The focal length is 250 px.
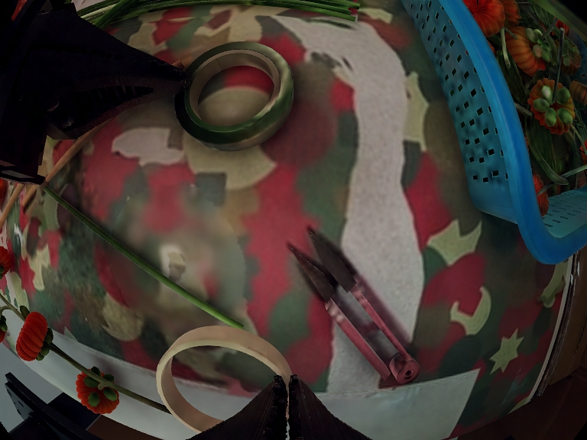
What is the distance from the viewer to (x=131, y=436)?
692 mm

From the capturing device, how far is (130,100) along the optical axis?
0.313 feet

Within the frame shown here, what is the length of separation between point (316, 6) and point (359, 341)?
201 mm

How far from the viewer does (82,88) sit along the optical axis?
6.5 centimetres

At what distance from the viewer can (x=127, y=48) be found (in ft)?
0.233

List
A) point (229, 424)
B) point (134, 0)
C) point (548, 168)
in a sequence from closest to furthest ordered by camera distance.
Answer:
point (229, 424), point (548, 168), point (134, 0)

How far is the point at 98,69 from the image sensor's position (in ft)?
0.209

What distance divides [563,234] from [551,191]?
2.37 inches

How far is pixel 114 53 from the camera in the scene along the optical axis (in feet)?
0.220

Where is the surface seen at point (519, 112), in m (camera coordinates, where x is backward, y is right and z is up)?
(-0.091, 0.134, 0.064)

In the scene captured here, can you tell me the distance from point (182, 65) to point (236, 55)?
35 mm

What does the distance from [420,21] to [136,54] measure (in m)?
0.161

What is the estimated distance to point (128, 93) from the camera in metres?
0.092

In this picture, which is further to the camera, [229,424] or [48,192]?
[48,192]

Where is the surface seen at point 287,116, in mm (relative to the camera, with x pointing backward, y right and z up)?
(-116, -3, 52)

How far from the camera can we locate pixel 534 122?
8.5cm

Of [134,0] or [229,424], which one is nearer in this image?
[229,424]
